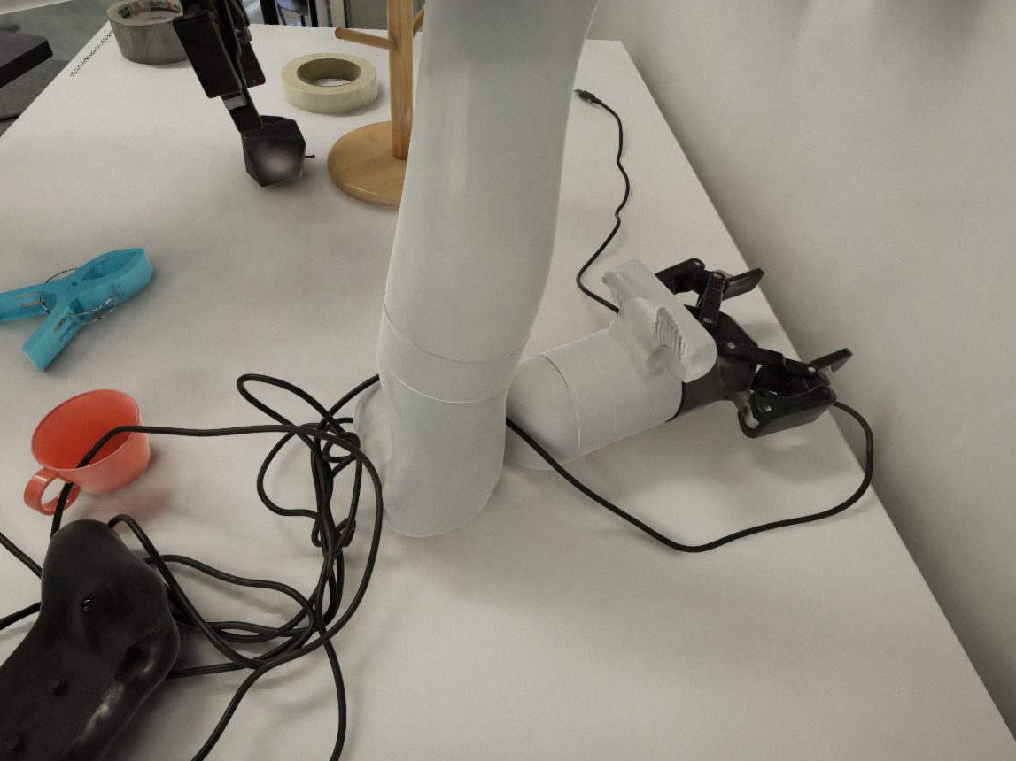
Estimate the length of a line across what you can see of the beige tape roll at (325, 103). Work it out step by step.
True size ≈ 11.2 cm
Edges: (281, 83), (376, 83)
Apparent size = 376 − 281 = 95 px
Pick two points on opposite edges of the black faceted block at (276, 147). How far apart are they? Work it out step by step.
True size ≈ 6.7 cm
Edges: (269, 115), (285, 181)
Apparent size = √((285 − 269)² + (181 − 115)²) = 68 px
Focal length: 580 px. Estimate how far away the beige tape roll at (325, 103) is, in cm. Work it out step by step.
Depth = focal length × true size / apparent size = 580 × 11.2 / 95 = 68.4 cm
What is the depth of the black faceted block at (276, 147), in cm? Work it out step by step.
Depth = focal length × true size / apparent size = 580 × 6.7 / 68 = 57.1 cm
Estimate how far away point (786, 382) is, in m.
0.408
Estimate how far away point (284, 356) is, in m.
0.444
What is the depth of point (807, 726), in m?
0.302
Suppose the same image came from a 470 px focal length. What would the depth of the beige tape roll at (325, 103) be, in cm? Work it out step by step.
Depth = focal length × true size / apparent size = 470 × 11.2 / 95 = 55.4 cm
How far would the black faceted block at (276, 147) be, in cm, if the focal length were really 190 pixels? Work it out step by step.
Depth = focal length × true size / apparent size = 190 × 6.7 / 68 = 18.7 cm
